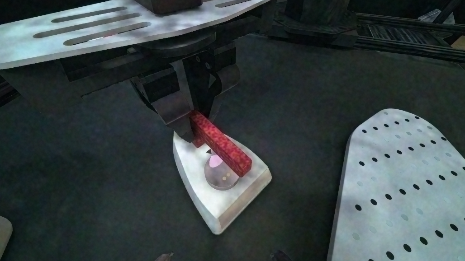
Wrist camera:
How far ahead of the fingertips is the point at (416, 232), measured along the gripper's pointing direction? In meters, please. About 0.034 m.
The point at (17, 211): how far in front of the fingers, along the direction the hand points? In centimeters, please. About 6.6 cm.
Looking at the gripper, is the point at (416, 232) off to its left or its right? Right.
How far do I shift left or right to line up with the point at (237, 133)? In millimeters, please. Right 17 mm.
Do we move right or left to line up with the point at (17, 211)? Left.
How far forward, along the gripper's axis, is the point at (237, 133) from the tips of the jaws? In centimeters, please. About 14.3 cm.
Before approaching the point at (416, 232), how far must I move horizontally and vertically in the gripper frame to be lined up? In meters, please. Right 0.148 m, down 0.020 m.
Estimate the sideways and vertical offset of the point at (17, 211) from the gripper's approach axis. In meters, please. Left 0.195 m, down 0.028 m.
